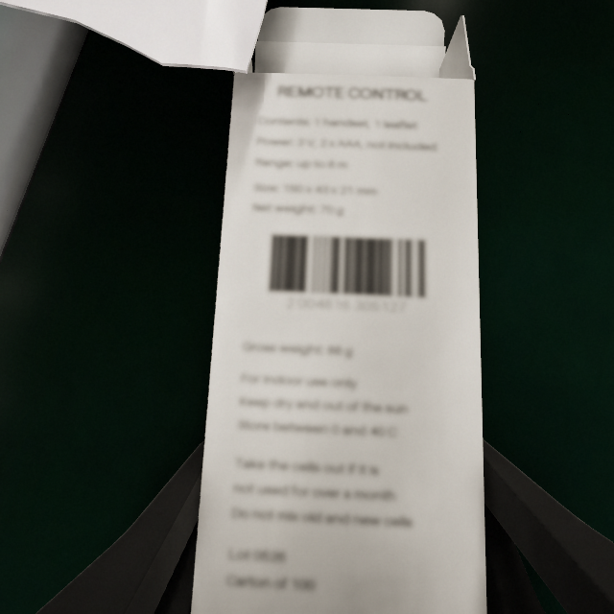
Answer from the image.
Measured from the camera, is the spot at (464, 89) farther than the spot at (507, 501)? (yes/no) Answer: Yes
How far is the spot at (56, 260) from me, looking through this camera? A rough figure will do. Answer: Around 13 centimeters
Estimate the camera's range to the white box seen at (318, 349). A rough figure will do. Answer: Around 9 centimeters
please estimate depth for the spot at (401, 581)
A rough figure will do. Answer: Around 9 centimeters
